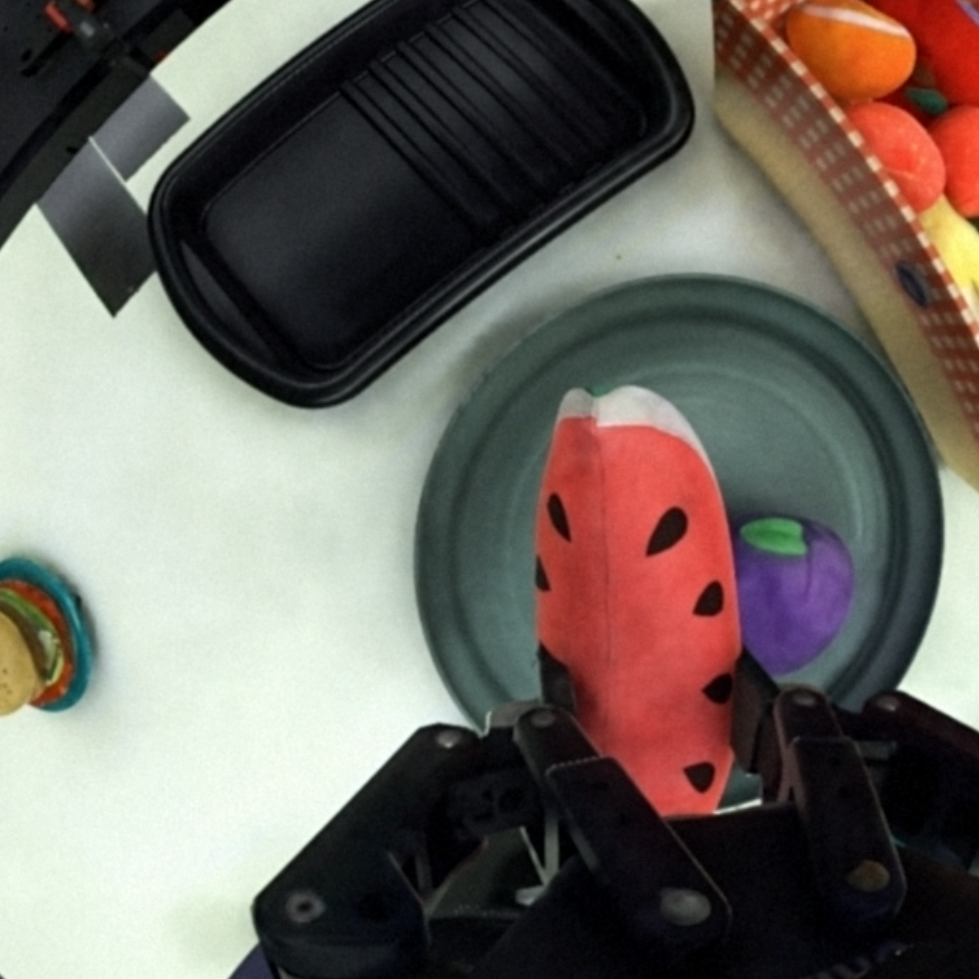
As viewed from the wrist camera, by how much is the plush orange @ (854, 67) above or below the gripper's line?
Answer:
up: 8.3 in
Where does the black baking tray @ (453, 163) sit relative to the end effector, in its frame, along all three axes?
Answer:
left: 2.4 in; up: 7.1 in; forward: 5.7 in
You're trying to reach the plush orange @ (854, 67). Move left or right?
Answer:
right
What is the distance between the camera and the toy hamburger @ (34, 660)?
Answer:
approx. 11.1 in
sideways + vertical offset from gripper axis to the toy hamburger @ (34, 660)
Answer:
left: 11.3 in; down: 2.2 in
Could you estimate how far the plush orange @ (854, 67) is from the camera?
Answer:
approx. 6.6 in
